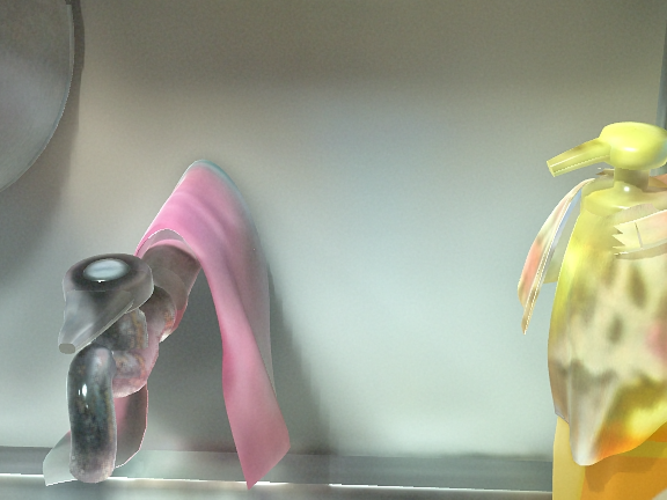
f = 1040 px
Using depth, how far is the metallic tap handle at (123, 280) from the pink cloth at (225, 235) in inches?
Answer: It comes to 6.0 in.
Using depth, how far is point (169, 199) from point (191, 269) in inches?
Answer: It comes to 2.2 in.
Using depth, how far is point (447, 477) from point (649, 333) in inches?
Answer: It comes to 10.9 in.
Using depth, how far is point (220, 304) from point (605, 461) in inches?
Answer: It comes to 8.5 in.
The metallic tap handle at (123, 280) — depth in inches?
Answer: Looks like 17.4 in.
